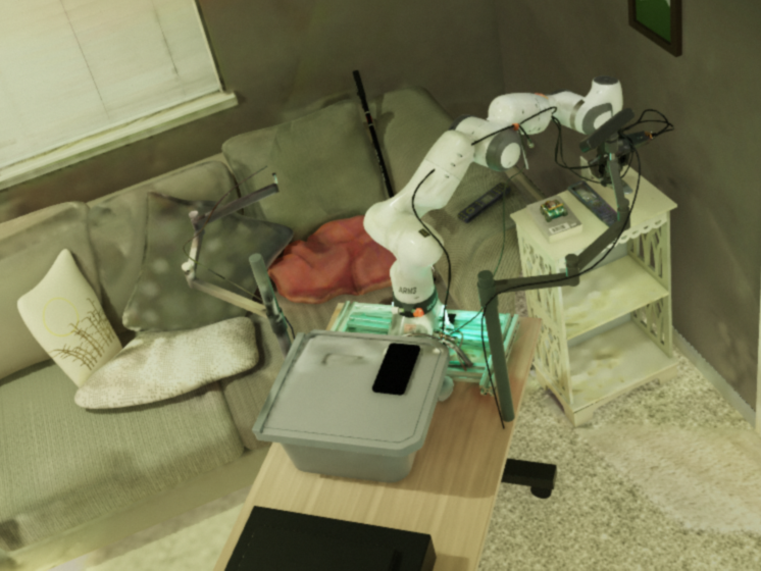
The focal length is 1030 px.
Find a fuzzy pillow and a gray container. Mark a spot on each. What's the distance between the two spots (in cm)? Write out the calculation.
Fuzzy pillow: pixel (190, 362), depth ≈ 339.3 cm
Gray container: pixel (390, 428), depth ≈ 239.6 cm
Gap across the image ≈ 61.2 cm
Depth gap = 339.3 - 239.6 = 99.7 cm
Total distance = √(gap across the image² + depth gap²) = √(61.2² + 99.7²) = 117.0 cm
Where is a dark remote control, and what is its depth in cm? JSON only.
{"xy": [489, 202], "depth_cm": 335.1}
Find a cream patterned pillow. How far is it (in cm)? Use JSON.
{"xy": [79, 349], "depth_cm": 342.8}
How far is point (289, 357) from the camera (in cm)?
263.9
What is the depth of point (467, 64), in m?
4.221
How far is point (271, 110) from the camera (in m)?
4.038
